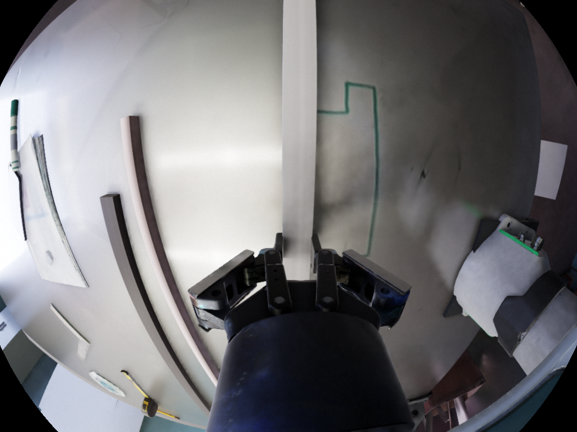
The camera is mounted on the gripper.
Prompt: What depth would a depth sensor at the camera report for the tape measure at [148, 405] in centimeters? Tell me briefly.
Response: Around 40.4cm.

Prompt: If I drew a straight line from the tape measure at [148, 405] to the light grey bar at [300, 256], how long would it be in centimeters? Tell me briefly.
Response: approx 76.6cm

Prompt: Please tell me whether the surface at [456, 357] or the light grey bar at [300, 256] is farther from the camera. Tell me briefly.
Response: The surface at [456, 357], by depth.

